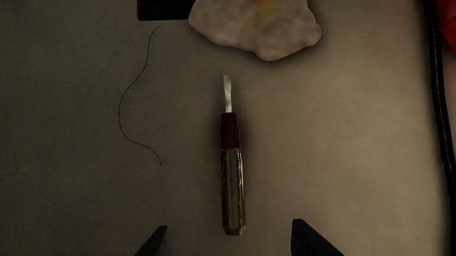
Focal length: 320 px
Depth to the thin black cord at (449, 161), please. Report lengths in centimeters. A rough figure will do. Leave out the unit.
18
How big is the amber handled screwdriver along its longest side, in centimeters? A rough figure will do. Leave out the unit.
9
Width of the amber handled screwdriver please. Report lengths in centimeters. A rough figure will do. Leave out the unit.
1
